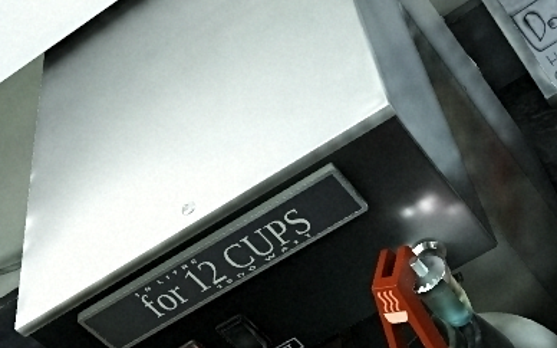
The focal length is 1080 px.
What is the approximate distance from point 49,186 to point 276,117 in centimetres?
15.8

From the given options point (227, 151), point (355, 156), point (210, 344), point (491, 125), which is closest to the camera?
point (355, 156)

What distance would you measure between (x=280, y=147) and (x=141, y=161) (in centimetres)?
9.7

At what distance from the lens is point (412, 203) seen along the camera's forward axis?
508mm

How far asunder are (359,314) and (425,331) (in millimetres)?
69

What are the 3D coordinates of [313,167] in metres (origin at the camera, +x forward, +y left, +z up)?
(0.488, -0.016, 0.003)

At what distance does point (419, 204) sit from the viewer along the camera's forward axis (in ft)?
1.671

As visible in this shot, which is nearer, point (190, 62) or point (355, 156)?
point (355, 156)

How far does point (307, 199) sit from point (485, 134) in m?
0.336

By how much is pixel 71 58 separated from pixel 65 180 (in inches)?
5.03

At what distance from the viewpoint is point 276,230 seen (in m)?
0.504

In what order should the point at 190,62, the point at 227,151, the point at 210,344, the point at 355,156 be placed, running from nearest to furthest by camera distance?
1. the point at 355,156
2. the point at 227,151
3. the point at 210,344
4. the point at 190,62

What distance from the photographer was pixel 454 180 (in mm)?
520

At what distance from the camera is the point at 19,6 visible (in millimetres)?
685

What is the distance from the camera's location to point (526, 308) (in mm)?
869

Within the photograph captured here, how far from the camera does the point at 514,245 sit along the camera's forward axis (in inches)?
32.56

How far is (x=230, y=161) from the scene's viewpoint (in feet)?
1.677

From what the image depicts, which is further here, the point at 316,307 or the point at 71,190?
the point at 71,190

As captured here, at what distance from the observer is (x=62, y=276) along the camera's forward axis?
0.533 m

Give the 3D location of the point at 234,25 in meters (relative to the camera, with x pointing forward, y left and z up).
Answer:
(0.594, 0.024, 0.082)

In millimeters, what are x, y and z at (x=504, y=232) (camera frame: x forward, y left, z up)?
(817, -170, -44)

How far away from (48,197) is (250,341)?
0.141 metres

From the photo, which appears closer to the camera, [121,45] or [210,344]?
[210,344]
